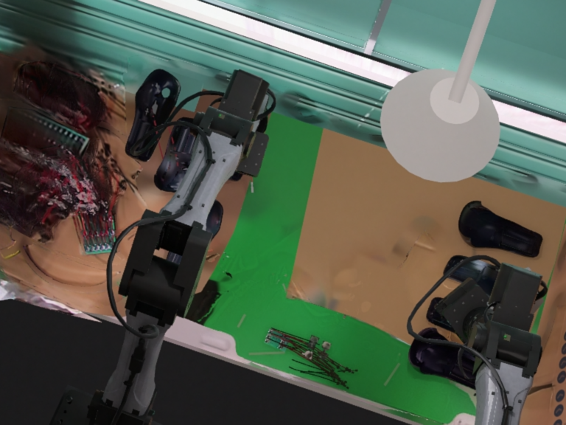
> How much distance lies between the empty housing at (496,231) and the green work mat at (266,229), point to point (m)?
around 0.37 metres
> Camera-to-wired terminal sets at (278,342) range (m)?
around 1.92 metres
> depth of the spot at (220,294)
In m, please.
around 1.94 metres
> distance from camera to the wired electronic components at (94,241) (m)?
around 1.94 metres
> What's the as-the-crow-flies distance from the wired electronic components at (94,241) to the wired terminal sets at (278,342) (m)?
around 0.33 metres
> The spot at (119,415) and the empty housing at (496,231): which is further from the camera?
the empty housing at (496,231)
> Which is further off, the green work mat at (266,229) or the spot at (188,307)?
the green work mat at (266,229)
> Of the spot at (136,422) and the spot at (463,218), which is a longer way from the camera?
the spot at (463,218)
